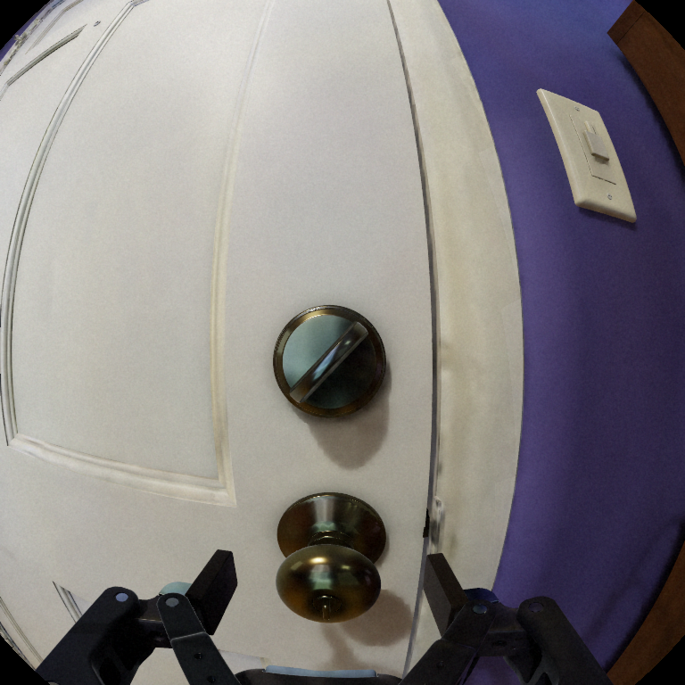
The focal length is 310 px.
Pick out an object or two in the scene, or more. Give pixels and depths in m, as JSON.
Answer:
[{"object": "light switch", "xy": [566, 119], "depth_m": 0.168}]

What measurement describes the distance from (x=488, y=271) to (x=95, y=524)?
35.2cm

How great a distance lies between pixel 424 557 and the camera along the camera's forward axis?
18.1cm

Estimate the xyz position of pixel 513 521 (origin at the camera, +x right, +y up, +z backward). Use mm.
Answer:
(120, -125, -169)

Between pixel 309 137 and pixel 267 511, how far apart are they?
247mm

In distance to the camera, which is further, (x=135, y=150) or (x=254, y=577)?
(x=135, y=150)

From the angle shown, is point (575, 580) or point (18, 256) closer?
point (575, 580)

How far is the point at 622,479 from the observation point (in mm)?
169

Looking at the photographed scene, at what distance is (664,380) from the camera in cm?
17.1

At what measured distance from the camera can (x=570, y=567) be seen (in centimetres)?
16.8

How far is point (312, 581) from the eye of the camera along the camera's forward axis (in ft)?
0.364

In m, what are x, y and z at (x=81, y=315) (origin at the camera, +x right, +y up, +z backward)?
(-0.210, 0.022, -0.187)

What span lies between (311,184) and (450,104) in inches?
4.73

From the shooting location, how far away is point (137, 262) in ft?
0.616

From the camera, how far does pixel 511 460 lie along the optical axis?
0.504 ft

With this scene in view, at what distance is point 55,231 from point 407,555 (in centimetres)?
40.0

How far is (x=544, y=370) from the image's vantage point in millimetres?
172
